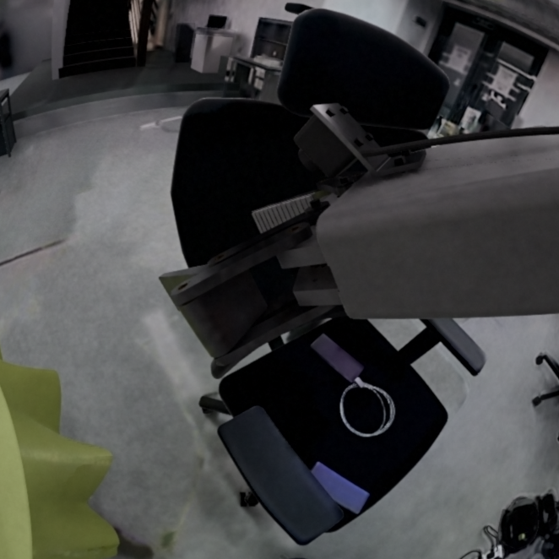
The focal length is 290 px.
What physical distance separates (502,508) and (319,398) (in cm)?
131.6

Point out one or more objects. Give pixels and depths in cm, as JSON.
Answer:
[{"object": "white coiled cable", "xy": [359, 382], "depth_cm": 70.8}, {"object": "black office chair", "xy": [279, 390], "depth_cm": 67.4}, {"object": "black bag", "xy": [525, 507], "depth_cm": 73.3}, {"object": "dark purple flat box", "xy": [331, 352], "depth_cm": 76.1}]

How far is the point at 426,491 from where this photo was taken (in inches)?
35.79

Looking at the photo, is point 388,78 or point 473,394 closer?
point 388,78

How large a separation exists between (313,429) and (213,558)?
0.669 metres

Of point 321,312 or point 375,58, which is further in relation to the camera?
point 375,58

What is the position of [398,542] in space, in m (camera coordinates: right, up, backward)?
(0.447, -1.044, -0.751)

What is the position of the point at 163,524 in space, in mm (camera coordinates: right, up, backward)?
(-409, -835, -698)

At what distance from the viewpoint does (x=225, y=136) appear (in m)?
0.275

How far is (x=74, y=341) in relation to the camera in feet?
3.468

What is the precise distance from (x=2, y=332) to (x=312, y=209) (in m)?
1.615

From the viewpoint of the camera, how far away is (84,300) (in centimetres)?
120.1

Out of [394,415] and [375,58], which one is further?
[394,415]

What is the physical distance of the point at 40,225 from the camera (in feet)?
4.656

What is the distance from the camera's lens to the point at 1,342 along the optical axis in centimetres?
91.7

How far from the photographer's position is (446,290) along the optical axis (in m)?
0.072

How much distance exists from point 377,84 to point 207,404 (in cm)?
102.9

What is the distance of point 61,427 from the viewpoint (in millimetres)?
809
